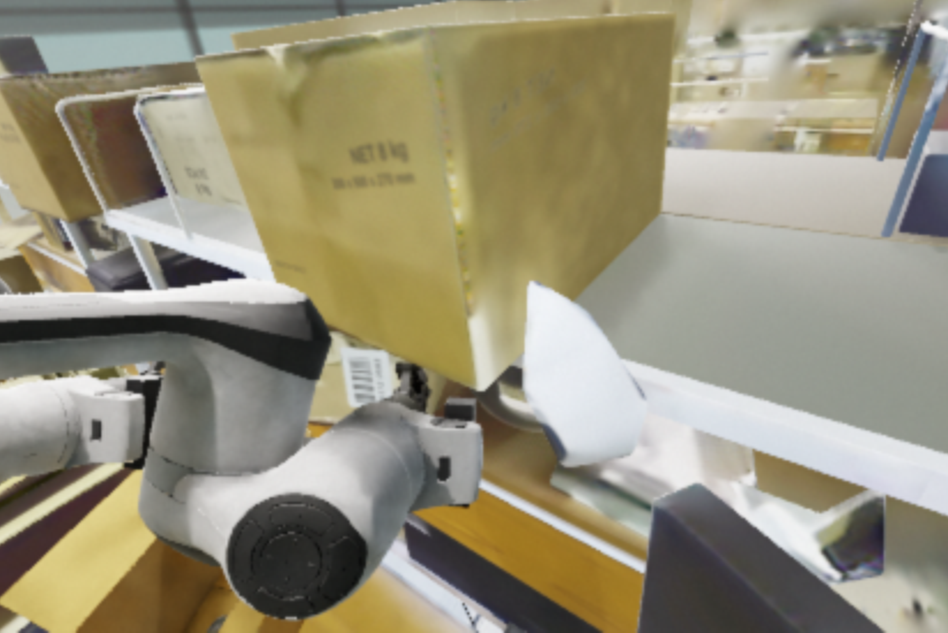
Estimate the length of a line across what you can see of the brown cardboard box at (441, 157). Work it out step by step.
Physical span ~ 27.0 cm
Endpoints: (434, 25), (454, 382)
Span in the image = sqrt((454 - 434)**2 + (382 - 25)**2) = 358 px
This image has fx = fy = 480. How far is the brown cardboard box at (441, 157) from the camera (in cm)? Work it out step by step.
Depth = focal length * physical span / span in the image = 480 * 27.0 / 358 = 36.2 cm
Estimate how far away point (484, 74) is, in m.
0.322
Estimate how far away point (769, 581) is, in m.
0.243
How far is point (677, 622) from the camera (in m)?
0.316
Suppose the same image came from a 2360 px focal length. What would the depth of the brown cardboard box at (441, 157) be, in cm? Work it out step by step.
Depth = focal length * physical span / span in the image = 2360 * 27.0 / 358 = 178.0 cm
